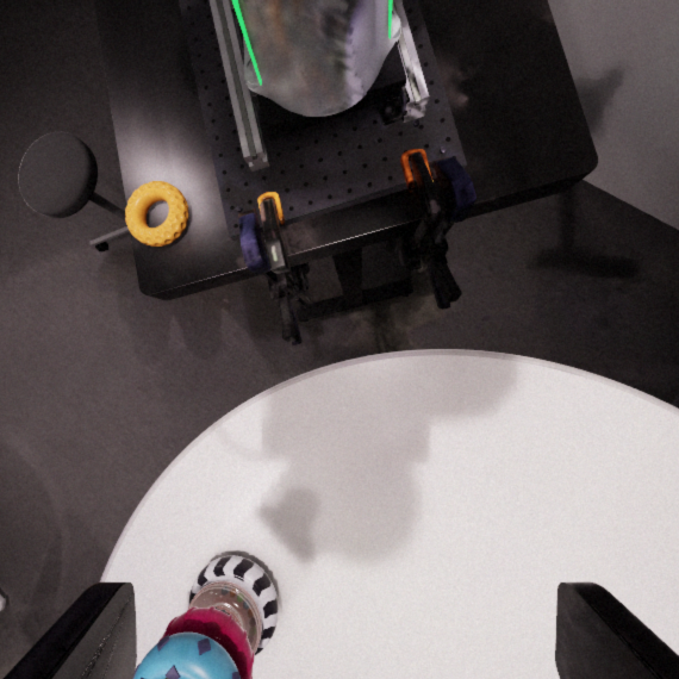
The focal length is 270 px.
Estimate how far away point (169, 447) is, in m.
1.489
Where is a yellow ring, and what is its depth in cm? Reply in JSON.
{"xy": [164, 191], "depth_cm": 35.8}
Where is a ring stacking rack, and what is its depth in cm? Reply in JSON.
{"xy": [225, 565], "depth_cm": 30.2}
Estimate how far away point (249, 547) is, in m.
0.324
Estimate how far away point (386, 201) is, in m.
0.341
